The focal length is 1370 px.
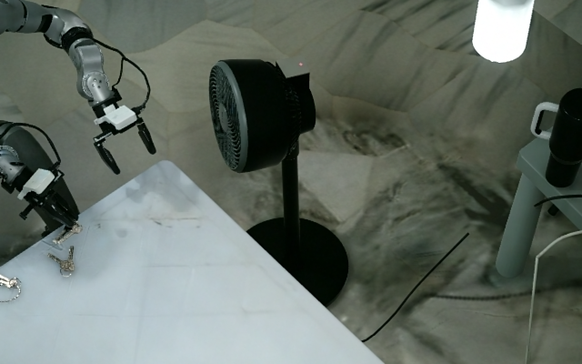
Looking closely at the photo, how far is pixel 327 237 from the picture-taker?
3625 mm

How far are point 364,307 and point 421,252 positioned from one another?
0.231m

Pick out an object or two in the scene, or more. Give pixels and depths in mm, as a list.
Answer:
- keys (75, 230): 2705 mm
- black tumbler (569, 148): 3051 mm

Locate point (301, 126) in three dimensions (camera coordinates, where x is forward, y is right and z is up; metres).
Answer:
(3.012, 0.023, 0.123)

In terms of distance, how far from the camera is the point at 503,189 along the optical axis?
12.329 ft

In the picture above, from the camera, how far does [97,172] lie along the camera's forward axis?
3.792 meters

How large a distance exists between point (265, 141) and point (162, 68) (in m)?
1.174

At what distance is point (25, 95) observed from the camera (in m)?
3.959

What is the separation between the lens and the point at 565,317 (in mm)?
3515

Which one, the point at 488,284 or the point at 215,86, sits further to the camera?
the point at 488,284

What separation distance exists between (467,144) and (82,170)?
1079mm

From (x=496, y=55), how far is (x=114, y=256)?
5.835 ft

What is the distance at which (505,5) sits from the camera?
100.6 cm

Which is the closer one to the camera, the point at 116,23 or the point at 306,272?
the point at 306,272

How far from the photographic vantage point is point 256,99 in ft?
9.520

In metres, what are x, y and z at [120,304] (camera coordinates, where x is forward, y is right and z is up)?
(2.664, -0.331, -0.238)

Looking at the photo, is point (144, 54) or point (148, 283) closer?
point (148, 283)

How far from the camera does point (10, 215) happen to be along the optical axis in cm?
370.5
